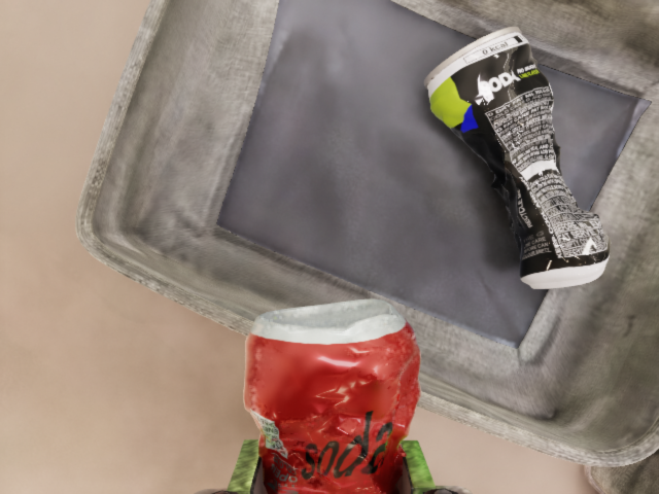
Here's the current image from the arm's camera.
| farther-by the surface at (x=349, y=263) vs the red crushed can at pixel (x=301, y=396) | 178 mm |
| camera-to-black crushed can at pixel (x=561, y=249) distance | 279 mm |
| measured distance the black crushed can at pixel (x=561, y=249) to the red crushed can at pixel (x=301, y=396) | 169 mm |
